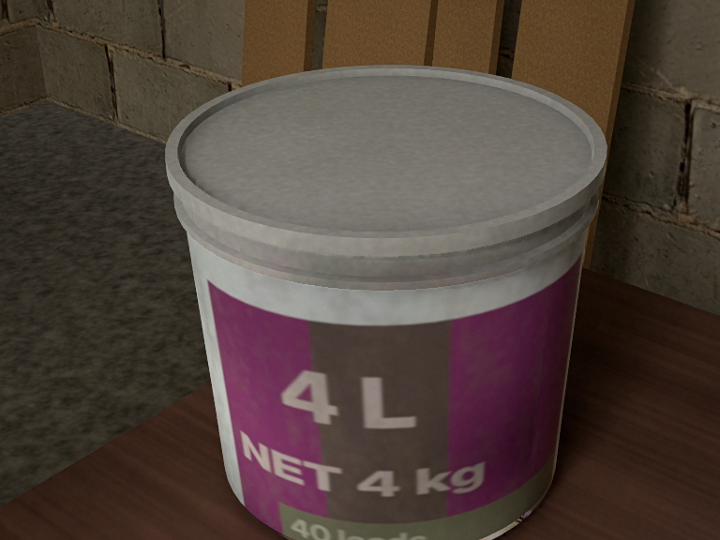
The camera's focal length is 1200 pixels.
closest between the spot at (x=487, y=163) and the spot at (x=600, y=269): the spot at (x=487, y=163)
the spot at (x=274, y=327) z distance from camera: 55.9cm
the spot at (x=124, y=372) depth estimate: 190.9cm
